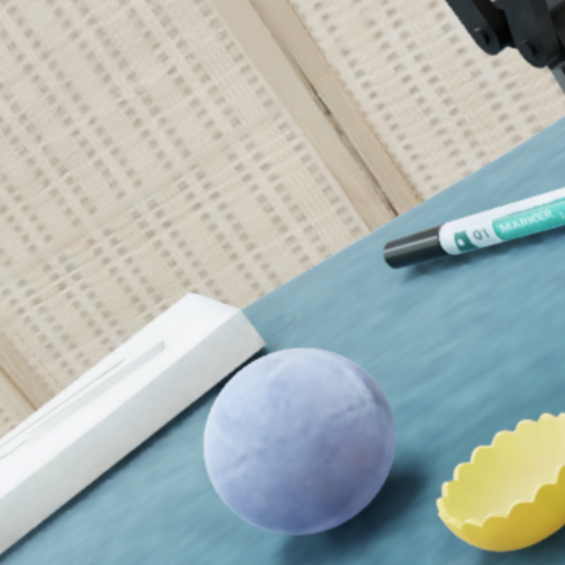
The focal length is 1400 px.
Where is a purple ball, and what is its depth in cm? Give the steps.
Position in the image: (309, 456)
Edge pixels: (203, 441), (395, 441)
Apparent span = 395 - 203 = 192 px
Real span ~ 6.2 cm
Depth = focal length * real span / apparent span = 1400 * 6.2 / 192 = 45.2 cm
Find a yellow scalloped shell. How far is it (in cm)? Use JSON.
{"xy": [499, 476], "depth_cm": 41.1}
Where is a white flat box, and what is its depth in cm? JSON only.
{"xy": [163, 366], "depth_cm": 69.0}
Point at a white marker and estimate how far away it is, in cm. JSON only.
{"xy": [453, 239], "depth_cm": 62.9}
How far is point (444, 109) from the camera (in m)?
1.185
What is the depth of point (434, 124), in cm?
120.0
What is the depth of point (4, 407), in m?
1.513
